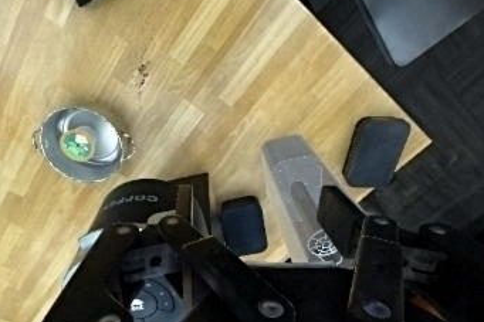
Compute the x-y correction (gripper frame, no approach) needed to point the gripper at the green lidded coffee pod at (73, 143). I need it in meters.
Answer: left: 0.223 / down: 0.050
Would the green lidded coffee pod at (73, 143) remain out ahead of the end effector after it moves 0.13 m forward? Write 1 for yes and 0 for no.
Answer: 1
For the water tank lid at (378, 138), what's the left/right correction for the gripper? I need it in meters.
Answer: right: 0.249
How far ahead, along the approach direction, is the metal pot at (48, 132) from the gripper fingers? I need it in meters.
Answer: 0.301
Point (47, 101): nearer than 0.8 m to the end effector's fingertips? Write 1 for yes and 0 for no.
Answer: 1
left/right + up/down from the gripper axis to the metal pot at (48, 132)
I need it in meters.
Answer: left: 0.262 / down: 0.035
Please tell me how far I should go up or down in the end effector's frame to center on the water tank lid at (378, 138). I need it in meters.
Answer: down: 0.047
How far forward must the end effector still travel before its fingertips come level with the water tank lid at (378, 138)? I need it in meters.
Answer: 0.309
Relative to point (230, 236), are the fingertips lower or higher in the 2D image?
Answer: higher
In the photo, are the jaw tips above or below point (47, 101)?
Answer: below
